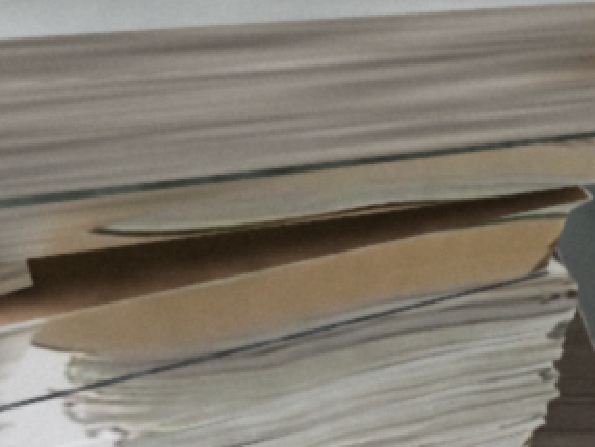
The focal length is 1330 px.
Query: What distance separates the stacked book at (67, 233) from the camera?
Result: It's roughly 43.3 centimeters from the lens.
Query: Give me the depth of pixel (96, 344).
Result: I'd say 44.6 centimeters.
Query: Pixel (573, 173) is how far from the camera?
Result: Somewhere near 51.0 centimeters.
Query: need distance pixel (442, 360) to the stacked book at (67, 233)
Result: ~15.3 centimeters
